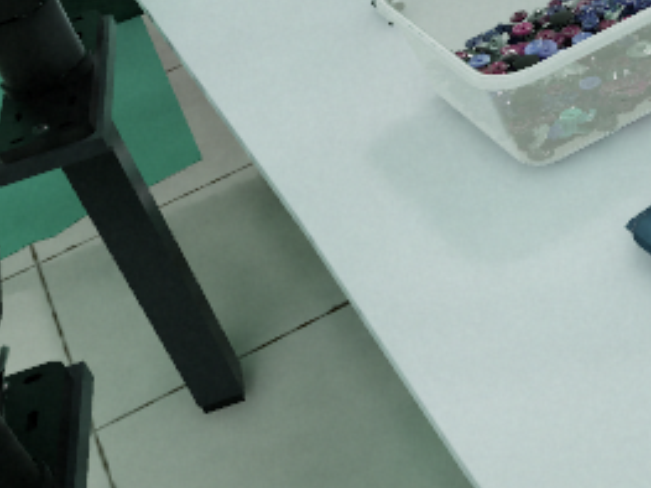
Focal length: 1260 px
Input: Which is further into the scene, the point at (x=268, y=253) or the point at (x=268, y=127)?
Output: The point at (x=268, y=253).
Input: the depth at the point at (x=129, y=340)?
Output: 1.3 m.
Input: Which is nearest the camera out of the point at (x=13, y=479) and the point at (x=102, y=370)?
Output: The point at (x=13, y=479).
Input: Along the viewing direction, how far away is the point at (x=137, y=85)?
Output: 1.8 m.
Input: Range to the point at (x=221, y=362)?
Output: 1.1 m.
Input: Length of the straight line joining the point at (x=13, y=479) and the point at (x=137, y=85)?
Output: 1.2 m.
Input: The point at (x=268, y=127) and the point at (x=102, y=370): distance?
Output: 0.5 m.
